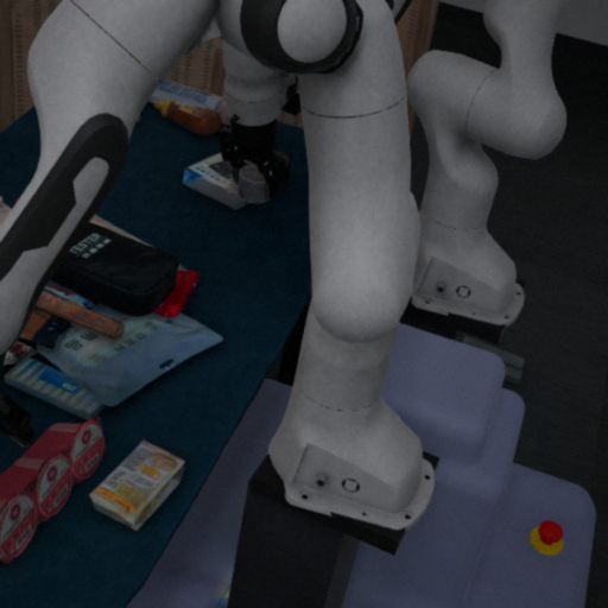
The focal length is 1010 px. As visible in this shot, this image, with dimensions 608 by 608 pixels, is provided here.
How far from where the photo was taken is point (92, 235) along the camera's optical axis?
1603 mm

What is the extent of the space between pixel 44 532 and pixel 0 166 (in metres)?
0.863

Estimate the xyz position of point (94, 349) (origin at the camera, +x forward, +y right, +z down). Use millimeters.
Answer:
(1458, -302, 66)

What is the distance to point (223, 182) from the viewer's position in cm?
186.4

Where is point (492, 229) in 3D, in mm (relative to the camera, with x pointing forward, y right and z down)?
(3433, 639, -252)

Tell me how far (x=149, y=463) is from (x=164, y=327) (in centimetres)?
29.1

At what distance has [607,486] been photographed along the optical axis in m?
2.516

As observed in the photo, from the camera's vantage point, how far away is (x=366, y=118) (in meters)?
1.002

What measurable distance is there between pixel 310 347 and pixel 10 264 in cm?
44.7

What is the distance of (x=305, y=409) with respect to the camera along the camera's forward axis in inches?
49.03

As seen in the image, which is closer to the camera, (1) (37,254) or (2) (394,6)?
(1) (37,254)

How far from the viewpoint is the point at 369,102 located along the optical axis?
99.5cm

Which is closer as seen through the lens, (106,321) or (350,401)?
(350,401)

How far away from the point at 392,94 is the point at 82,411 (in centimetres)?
63.3

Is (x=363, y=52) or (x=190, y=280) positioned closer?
(x=363, y=52)

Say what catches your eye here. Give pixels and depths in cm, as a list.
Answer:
- black zip case (140, 272): 154.9 cm
- brown stick (59, 309): 149.6 cm
- pale blue-white pouch (153, 355): 146.5 cm

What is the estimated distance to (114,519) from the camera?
1.234m

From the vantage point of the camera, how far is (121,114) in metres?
0.875
